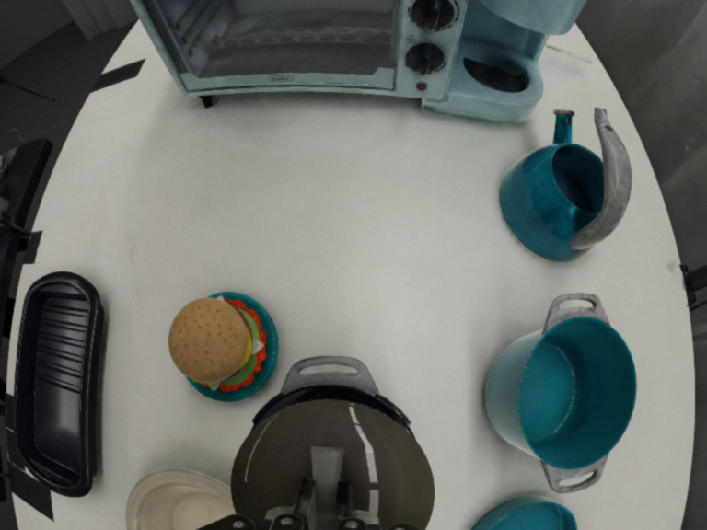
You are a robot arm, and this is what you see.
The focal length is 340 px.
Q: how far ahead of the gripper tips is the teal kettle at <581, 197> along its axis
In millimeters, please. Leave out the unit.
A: 161
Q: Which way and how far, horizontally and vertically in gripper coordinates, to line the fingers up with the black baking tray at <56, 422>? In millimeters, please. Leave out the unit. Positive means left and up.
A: [336, -58]
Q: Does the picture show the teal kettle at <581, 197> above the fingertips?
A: yes
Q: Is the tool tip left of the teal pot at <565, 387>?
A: yes
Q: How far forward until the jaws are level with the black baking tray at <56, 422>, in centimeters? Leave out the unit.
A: 12.0
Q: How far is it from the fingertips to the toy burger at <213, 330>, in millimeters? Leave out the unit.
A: 137
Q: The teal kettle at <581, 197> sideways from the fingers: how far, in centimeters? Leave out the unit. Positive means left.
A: -27.6
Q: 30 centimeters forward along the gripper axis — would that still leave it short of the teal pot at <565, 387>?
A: no
